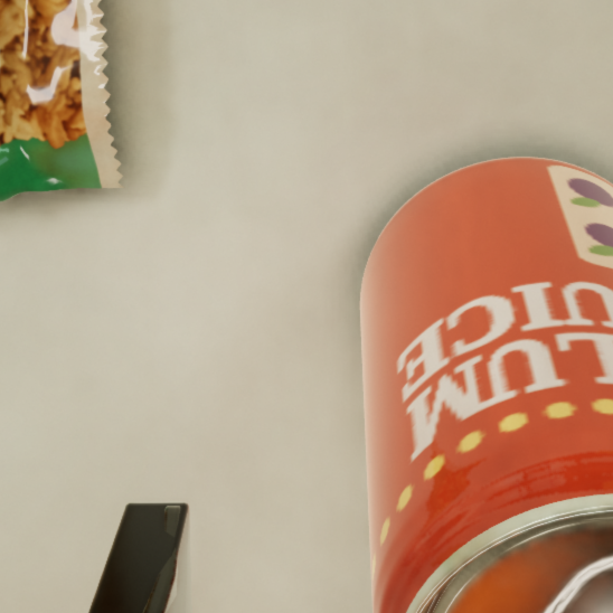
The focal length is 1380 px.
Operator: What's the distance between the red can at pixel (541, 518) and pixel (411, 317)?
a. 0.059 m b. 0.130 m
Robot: a.
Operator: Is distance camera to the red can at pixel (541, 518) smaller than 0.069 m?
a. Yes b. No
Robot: b.
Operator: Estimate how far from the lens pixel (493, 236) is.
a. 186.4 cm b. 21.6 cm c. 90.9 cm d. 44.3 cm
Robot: b.
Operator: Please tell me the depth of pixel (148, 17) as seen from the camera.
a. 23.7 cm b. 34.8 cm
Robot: a.
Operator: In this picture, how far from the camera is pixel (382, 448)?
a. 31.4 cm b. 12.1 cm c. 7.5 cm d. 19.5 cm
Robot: d.
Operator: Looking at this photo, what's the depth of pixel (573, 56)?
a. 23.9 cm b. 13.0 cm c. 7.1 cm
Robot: a.
